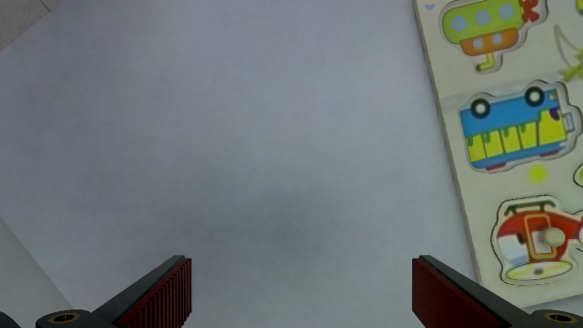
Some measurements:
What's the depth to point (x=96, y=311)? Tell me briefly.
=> It's 110 millimeters away.
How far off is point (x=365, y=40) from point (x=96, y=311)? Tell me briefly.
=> Somewhere around 254 millimeters.
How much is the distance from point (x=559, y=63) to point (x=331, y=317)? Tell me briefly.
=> roughly 237 millimeters
